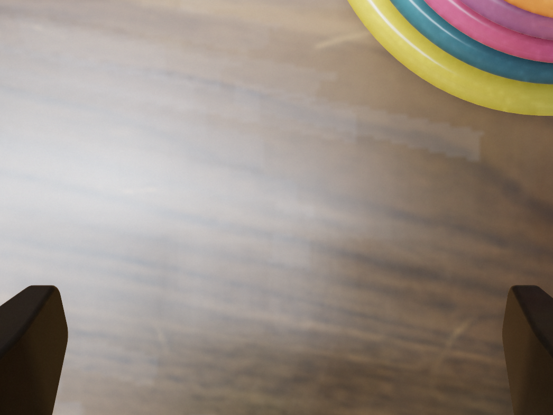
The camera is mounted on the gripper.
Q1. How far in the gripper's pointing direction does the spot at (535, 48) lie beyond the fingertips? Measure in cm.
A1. 3.1

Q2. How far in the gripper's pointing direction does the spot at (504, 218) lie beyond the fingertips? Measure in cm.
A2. 6.8

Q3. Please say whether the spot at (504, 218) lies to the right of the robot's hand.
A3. yes

